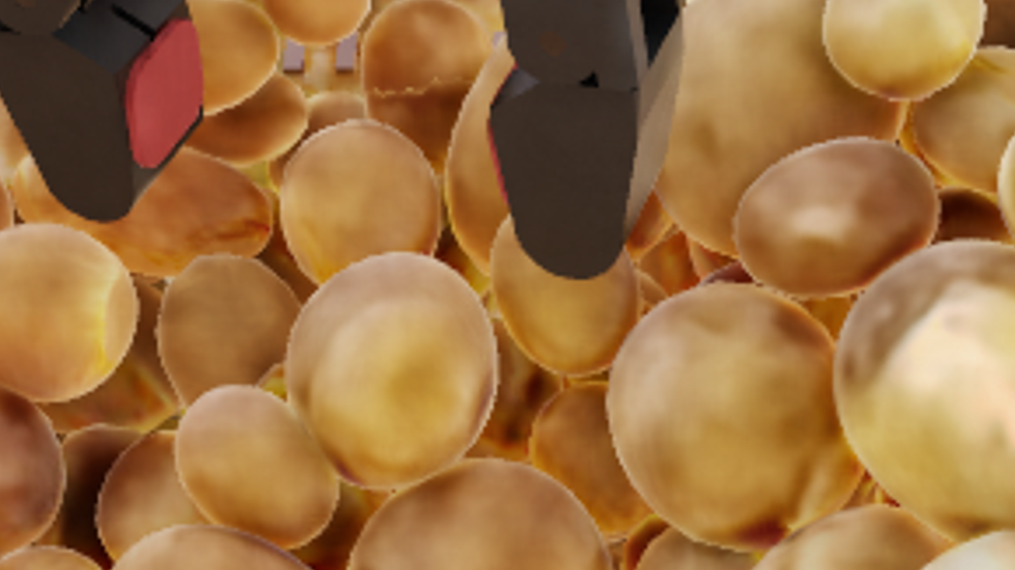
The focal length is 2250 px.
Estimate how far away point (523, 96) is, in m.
0.49
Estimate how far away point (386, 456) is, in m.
0.54
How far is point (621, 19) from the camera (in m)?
0.47
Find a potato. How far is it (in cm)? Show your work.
Pixel: (407, 323)
Opposite edges: (305, 428), (486, 307)
Span in the image = √((486 - 305)² + (428 - 307)²) = 218 px
True span ≈ 5.6 cm
Depth = focal length · true span / span in the image = 2250 · 5.6 / 218 = 57.8 cm
